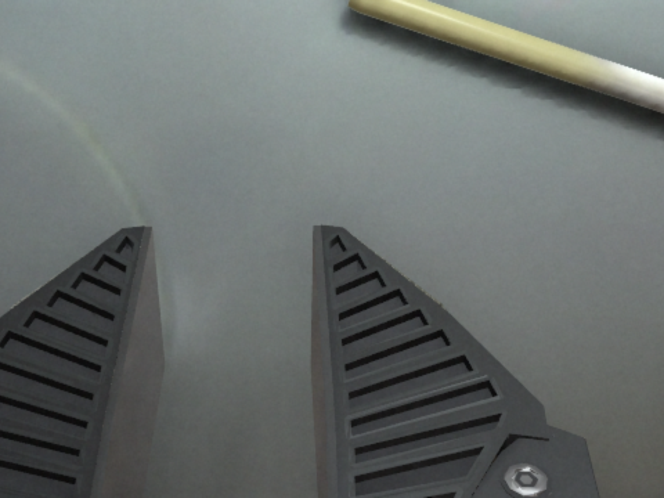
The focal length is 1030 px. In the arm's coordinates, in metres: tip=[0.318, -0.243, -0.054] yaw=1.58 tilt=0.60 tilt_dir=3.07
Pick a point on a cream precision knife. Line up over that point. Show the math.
Cream precision knife: pixel (458, 31)
Where the gripper would land: (233, 286)
Offset right in the image ≈ 0.039 m
Offset up in the image ≈ 0.047 m
Image right, in the arm's axes = (cos(yaw), sin(yaw)) = (cos(1.58), sin(1.58)) = (-0.009, 1.000)
Image up, in the arm's axes = (-sin(yaw), cos(yaw)) = (-1.000, -0.009)
Move = offset right × image right + offset up × image up = 0.039 × (-0.009, 1.000) + 0.047 × (-1.000, -0.009) = (-0.047, 0.039) m
New position = tip + move = (0.318, -0.243) + (-0.047, 0.039) = (0.271, -0.204) m
Length of the move = √((-0.047)² + 0.039²) = 0.061 m
Already lined up (within 0.02 m)? 0.061 ≥ 0.02, so no
